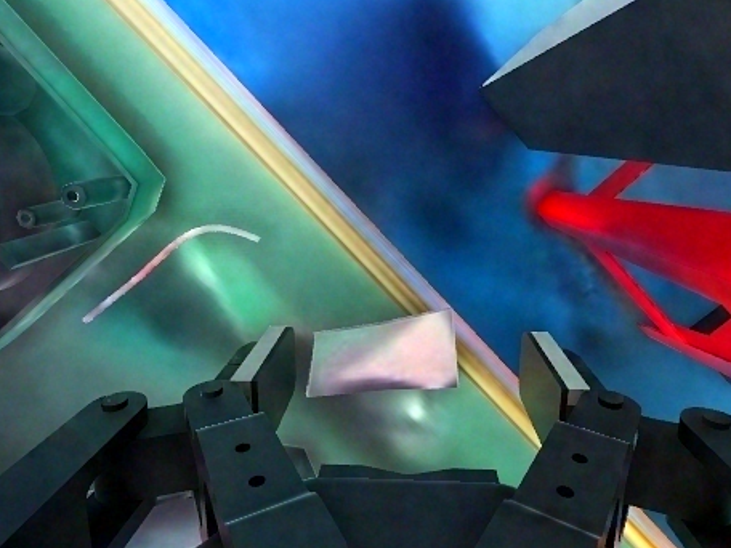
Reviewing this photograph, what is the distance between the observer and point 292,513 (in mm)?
66

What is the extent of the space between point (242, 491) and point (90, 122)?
4.43 inches

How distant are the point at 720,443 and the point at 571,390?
0.029 m

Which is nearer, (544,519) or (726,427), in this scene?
(544,519)

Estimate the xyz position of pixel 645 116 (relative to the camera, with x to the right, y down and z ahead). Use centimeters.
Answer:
(22.3, -12.7, 36.9)

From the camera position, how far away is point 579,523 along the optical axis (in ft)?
0.217

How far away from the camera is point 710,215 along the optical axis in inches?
20.31

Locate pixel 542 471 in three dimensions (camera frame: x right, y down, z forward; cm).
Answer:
(2.8, 3.0, 7.6)

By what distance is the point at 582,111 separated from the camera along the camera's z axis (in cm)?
47.5

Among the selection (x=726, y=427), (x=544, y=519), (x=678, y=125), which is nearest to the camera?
(x=544, y=519)

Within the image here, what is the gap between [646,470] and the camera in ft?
0.323

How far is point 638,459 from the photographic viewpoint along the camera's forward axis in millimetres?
98

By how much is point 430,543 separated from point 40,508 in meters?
0.059

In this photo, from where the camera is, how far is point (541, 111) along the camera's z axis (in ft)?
1.963

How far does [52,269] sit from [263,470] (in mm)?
126

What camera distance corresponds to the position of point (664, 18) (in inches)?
10.15

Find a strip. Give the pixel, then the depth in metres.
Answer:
(403, 366), 0.153 metres
